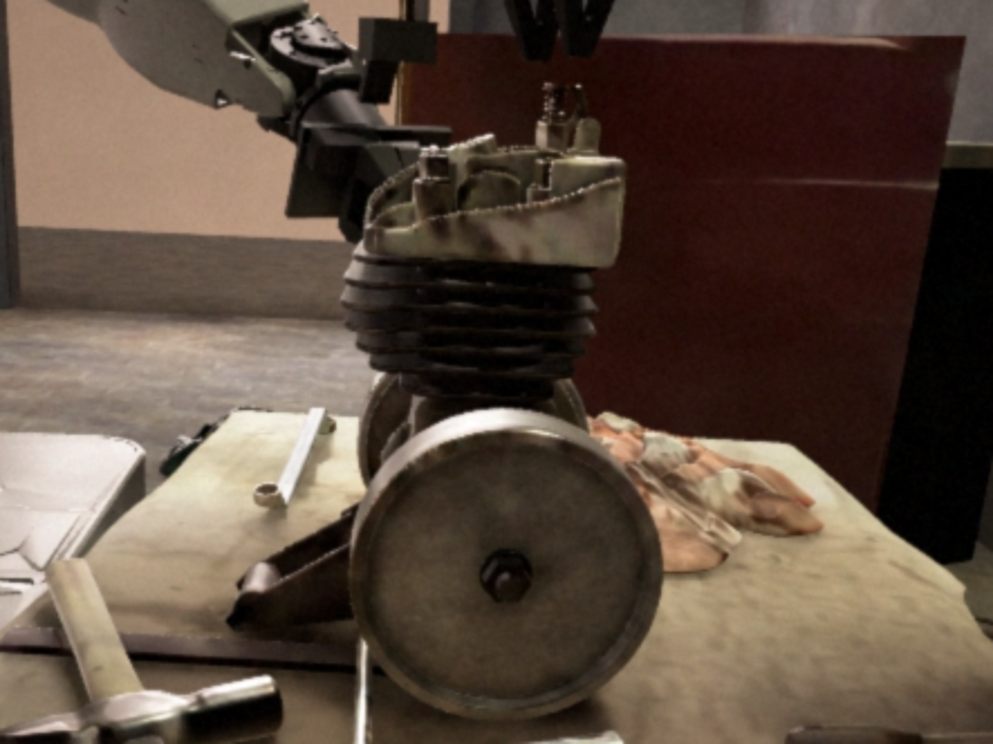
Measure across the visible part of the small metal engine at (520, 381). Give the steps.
Physical size ≈ 23.6 cm
Edges: (413, 694), (599, 154)
Apparent size = √((599 - 413)² + (694 - 154)²) = 571 px
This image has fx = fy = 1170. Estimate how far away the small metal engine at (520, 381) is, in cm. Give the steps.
Distance = focal length · physical size / apparent size = 1170 · 23.6 / 571 = 48.4 cm
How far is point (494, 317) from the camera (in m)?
0.510
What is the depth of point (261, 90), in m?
0.799
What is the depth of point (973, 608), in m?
1.417
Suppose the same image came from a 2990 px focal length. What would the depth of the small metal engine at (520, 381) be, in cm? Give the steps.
Distance = focal length · physical size / apparent size = 2990 · 23.6 / 571 = 123.6 cm
